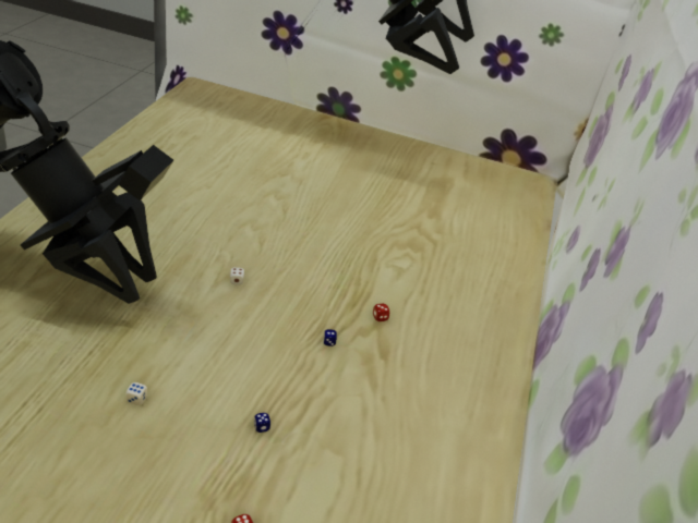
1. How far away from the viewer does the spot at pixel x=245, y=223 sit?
About 883 millimeters
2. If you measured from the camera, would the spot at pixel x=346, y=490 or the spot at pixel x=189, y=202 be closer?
The spot at pixel x=346, y=490
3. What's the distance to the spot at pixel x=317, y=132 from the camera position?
About 1092 millimeters
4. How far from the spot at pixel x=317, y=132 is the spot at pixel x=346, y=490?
About 615 millimeters
